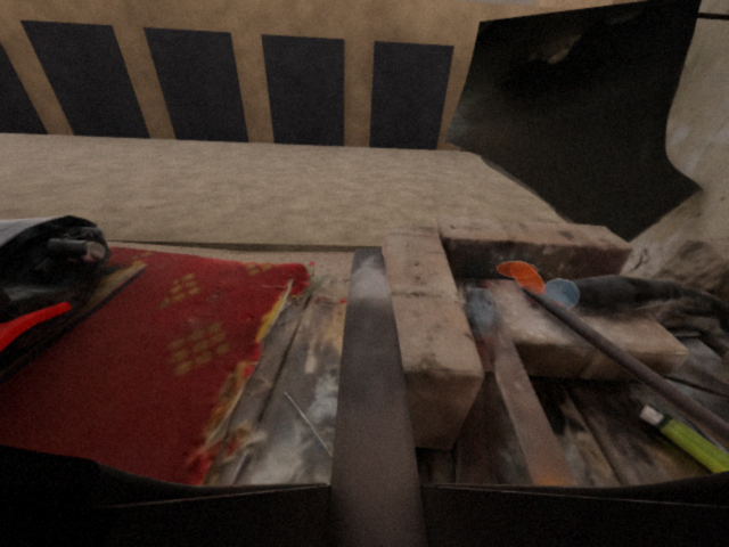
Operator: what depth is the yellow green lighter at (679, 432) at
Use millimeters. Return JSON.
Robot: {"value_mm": 224}
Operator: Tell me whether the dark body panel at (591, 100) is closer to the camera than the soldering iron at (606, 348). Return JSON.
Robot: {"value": false}
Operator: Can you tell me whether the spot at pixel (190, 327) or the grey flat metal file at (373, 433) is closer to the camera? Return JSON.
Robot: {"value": "grey flat metal file at (373, 433)"}
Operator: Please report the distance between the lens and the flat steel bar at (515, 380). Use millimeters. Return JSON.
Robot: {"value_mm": 199}
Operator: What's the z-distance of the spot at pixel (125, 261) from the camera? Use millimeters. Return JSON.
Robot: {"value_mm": 408}
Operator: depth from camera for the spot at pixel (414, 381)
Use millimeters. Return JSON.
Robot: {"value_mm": 168}
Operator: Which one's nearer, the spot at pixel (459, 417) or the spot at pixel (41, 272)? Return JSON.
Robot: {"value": "spot at pixel (459, 417)"}
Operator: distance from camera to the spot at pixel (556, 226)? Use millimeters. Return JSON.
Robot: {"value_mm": 331}
